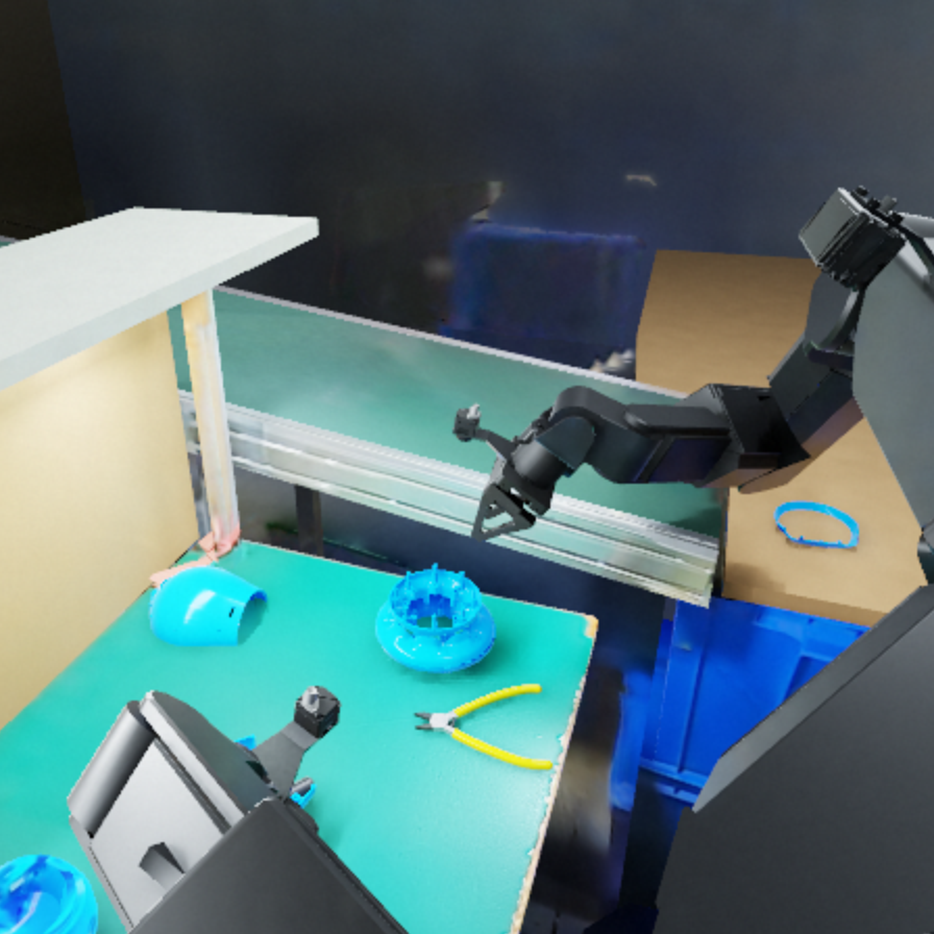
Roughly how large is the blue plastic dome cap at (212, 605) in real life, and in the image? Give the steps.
Actual size ≈ 12.6 cm
Edge pixels: (150, 605), (246, 605)
Size in the image = 246 - 150 = 96 px
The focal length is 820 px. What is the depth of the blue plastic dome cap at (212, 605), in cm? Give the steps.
Distance from the camera = focal length × actual size / size in the image = 820 × 12.6 / 96 = 107.6 cm
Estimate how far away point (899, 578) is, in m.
1.112
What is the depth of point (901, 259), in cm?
55.5
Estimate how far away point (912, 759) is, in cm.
27.5
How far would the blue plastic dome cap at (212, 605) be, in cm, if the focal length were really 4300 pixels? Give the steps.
Distance from the camera = focal length × actual size / size in the image = 4300 × 12.6 / 96 = 564.4 cm
